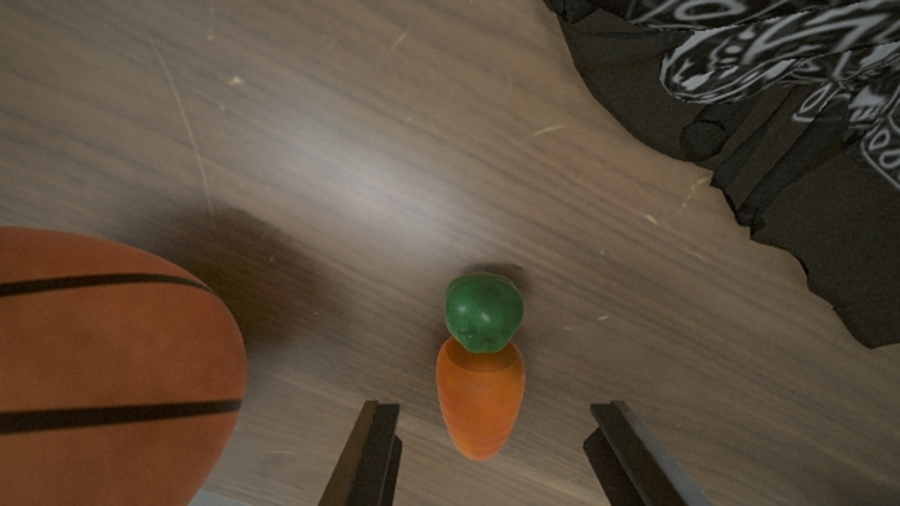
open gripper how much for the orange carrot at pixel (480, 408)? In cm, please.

3.7

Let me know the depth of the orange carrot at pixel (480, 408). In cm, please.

10.2

